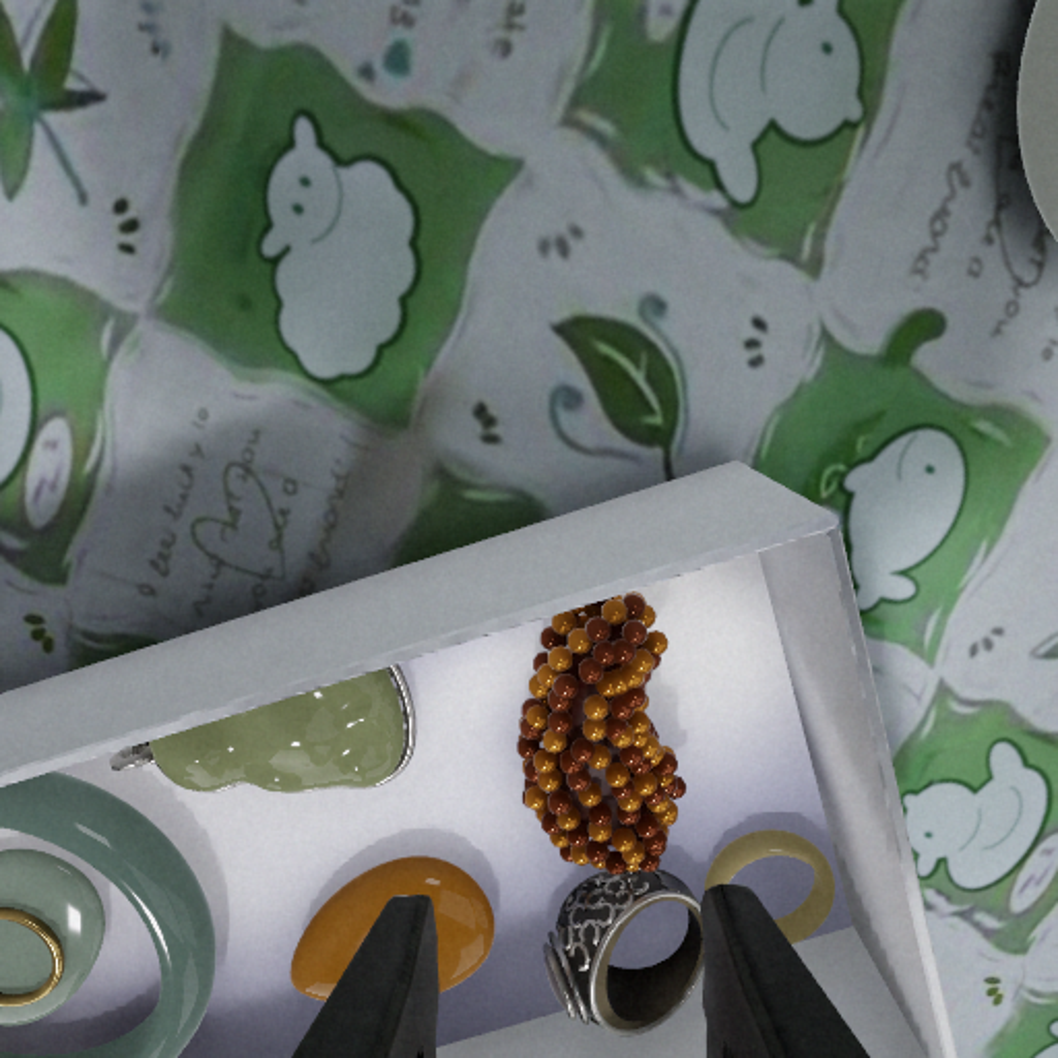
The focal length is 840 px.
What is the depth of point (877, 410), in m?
0.139
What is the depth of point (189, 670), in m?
0.119
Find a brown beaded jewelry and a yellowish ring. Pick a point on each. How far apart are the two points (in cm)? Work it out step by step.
Brown beaded jewelry: pixel (577, 709), depth ≈ 13.4 cm
Yellowish ring: pixel (734, 856), depth ≈ 14.7 cm
Difference across the image ≈ 4.0 cm
Depth difference = 14.7 − 13.4 = 1.3 cm
Distance = √(difference across the image² + depth difference²) = √(4.0² + 1.3²) = 4.2 cm
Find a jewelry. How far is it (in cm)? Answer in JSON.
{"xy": [54, 980], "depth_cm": 14.7}
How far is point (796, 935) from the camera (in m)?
0.151
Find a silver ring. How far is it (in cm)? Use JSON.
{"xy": [674, 982], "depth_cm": 15.2}
